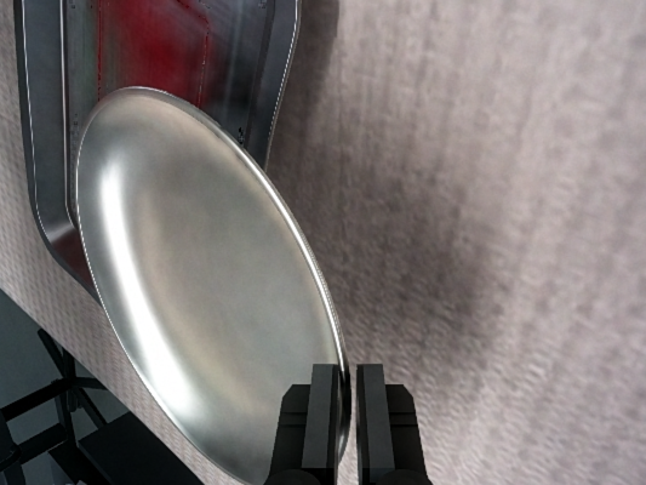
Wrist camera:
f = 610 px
Q1. how far is the small steel plate at (166, 279) from the point at (118, 73) in real life
Answer in metres. Answer in a sentence.
A1. I get 0.119 m.

Q2. how far is the point at (196, 335) from the point at (268, 264) in real life
Answer in metres. Answer in a sentence.
A2. I get 0.064 m.

Q3. how far is the point at (146, 23) from the point at (179, 173) in real life
Answer in metres. Answer in a sentence.
A3. I get 0.102 m.

Q4. how far is the point at (273, 123) from the point at (222, 201) in real life
Answer in metres. Answer in a sentence.
A4. I get 0.039 m.

Q5. Is the point at (273, 123) out past 0.09 m from the camera?
A5. Yes.

Q6. distance from camera to the small steel plate at (166, 279)? Answer in metres. Tell me briefly.
A6. Approximately 0.229 m.

Q7. What's the distance to the point at (268, 264) from the camera position? Answer in metres. Tell me briefly.
A7. Roughly 0.179 m.

